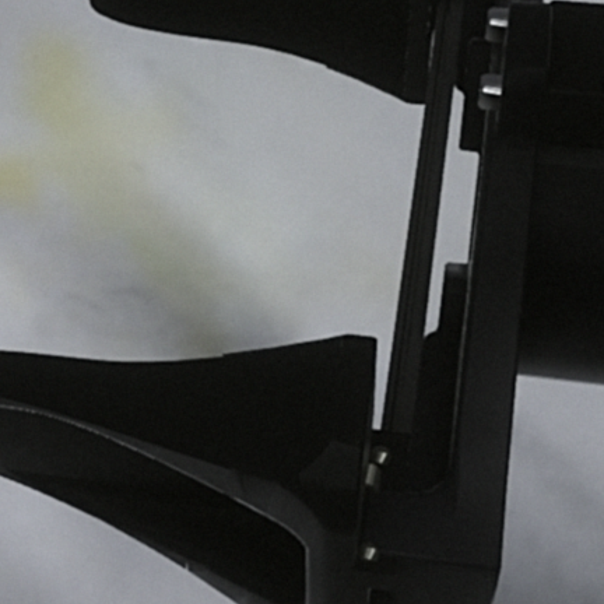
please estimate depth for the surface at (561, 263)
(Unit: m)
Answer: 0.207
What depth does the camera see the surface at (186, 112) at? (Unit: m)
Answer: 0.471
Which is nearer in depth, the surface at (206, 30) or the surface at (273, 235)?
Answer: surface at (206, 30)
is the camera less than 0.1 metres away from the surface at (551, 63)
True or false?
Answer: false
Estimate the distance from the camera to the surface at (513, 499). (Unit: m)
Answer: 0.458
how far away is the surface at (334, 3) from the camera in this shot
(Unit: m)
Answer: 0.270
